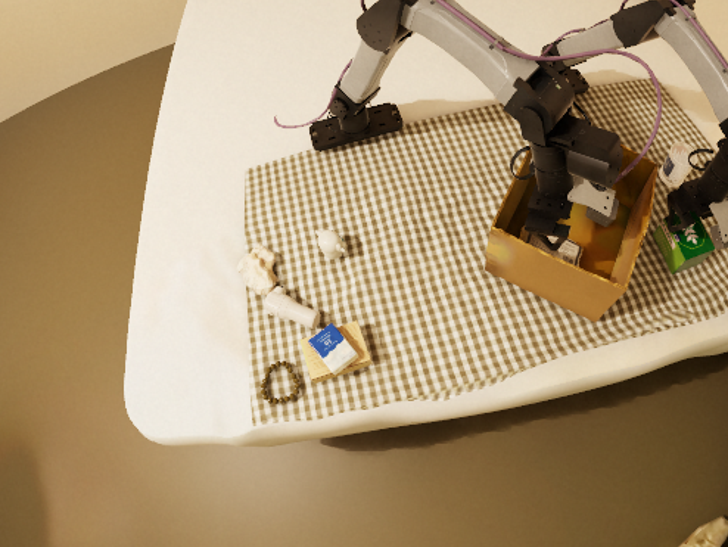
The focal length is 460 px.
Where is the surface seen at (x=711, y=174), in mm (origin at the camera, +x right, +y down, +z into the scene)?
(553, -159, 574)

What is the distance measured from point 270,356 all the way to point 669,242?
0.78 meters

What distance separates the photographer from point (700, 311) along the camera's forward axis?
700 mm

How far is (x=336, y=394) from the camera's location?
0.76 m

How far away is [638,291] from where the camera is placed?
29.70 inches

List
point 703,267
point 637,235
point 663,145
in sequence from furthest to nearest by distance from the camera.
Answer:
point 663,145 → point 703,267 → point 637,235

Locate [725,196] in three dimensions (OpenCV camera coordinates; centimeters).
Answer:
(59.5, -12.8, 58.3)

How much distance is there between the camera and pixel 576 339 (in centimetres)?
73.3

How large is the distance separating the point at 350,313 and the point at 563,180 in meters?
0.43

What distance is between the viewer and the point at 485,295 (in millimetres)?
794

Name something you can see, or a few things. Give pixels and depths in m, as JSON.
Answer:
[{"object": "off-white ribbed cylinder", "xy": [286, 305], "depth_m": 0.802}, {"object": "blue-white pocket tissue pack", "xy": [338, 344], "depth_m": 0.746}]

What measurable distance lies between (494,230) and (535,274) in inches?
4.52

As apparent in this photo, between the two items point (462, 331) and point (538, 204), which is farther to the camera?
point (462, 331)

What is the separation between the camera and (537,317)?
0.77 metres

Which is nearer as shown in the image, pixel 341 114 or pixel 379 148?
pixel 341 114

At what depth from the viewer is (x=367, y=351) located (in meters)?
0.75

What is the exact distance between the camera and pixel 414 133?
0.96 m

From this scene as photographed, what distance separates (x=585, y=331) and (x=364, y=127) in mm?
596
